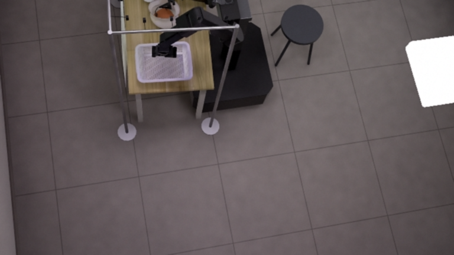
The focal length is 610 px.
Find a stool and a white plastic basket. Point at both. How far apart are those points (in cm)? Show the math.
Stool: at (303, 18), depth ~ 451.0 cm
White plastic basket: at (138, 48), depth ~ 388.7 cm
Gap in the image plane ~ 117.9 cm
Depth gap = 451.0 - 388.7 = 62.3 cm
Distance = sqrt(gap in the image plane**2 + depth gap**2) = sqrt(117.9**2 + 62.3**2) = 133.3 cm
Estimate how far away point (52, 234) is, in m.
4.285
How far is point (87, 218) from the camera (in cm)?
434.4
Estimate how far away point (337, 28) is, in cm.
502.5
